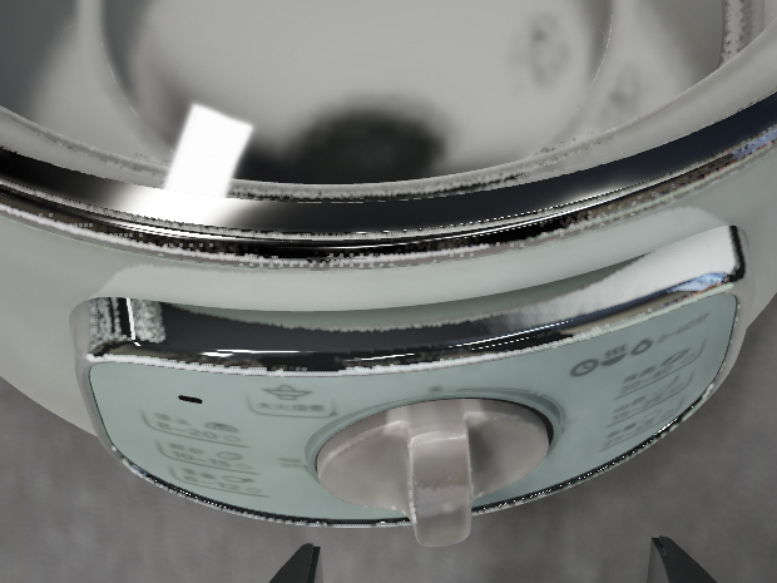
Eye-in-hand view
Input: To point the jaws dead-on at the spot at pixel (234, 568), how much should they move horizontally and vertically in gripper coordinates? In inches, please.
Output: It's 2.1 in to the left and 2.7 in down in the gripper's frame.
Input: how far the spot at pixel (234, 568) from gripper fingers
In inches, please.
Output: It's 4.8 in.
